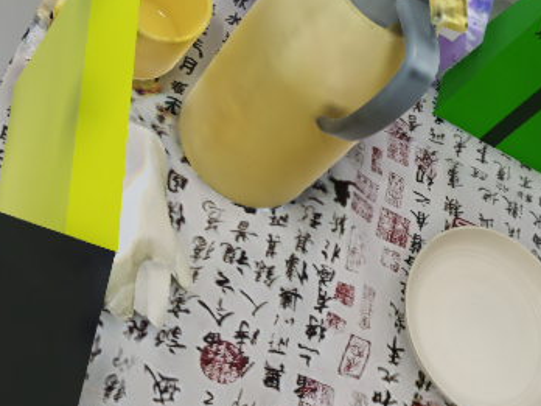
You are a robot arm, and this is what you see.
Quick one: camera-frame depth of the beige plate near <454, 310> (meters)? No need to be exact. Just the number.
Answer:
0.86
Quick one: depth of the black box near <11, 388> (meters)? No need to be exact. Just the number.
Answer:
0.43
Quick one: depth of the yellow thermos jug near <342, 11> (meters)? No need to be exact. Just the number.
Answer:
0.62
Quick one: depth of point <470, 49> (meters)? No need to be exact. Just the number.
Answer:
0.90
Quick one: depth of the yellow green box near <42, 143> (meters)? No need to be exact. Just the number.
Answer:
0.60
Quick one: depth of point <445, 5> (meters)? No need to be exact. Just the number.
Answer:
0.56
